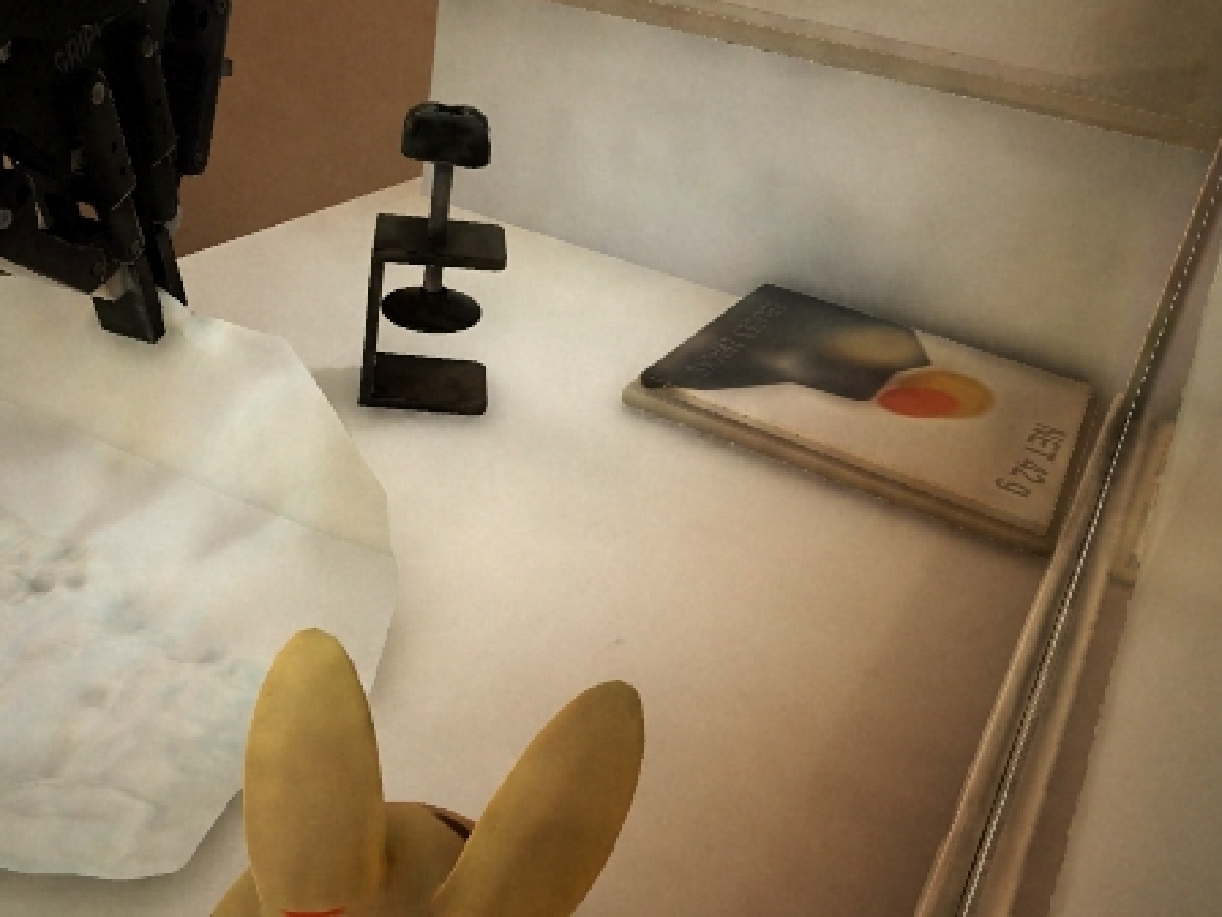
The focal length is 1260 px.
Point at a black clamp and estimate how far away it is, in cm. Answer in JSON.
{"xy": [445, 244], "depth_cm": 51.8}
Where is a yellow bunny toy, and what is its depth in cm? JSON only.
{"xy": [571, 801], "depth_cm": 18.5}
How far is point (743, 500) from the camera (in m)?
0.508
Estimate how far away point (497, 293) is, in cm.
66.8
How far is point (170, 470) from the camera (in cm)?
41.8
